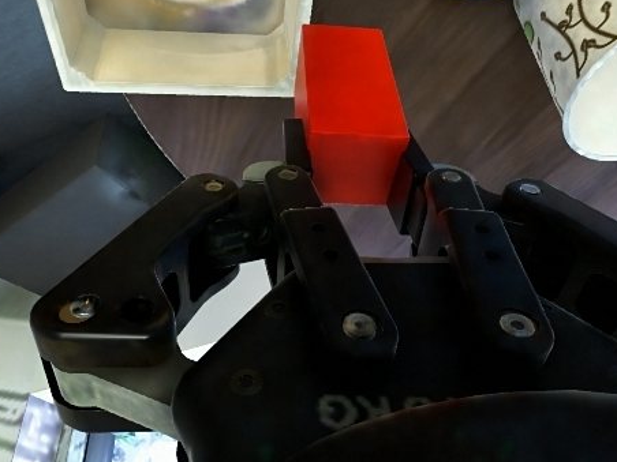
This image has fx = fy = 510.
Prompt: Quick one: depth of the red block at (339, 142)? Answer in a sentence.
Response: The red block at (339, 142) appears at a camera distance of 144 mm.

Prompt: Range to the spot at pixel (541, 214)? Answer in a sentence.
Response: Relative to the camera, the spot at pixel (541, 214) sits at a depth of 123 mm.

Prompt: Could you tell me how far apart the spot at pixel (333, 211) and the red block at (339, 142) really are? Answer in a sentence.
Response: Between the spot at pixel (333, 211) and the red block at (339, 142), the distance is 43 mm.

Prompt: Camera distance of the spot at pixel (194, 205)? Answer in a sentence.
Response: In camera coordinates, the spot at pixel (194, 205) has a depth of 112 mm.

Prompt: Determine the distance from the spot at pixel (598, 154) to the spot at pixel (294, 29). Answer in a sentence.
Response: The distance from the spot at pixel (598, 154) to the spot at pixel (294, 29) is 177 mm.

Prompt: Can you measure the spot at pixel (167, 145) to the spot at pixel (100, 68)? Answer in a sentence.
Response: The direct distance between the spot at pixel (167, 145) and the spot at pixel (100, 68) works out to 113 mm.

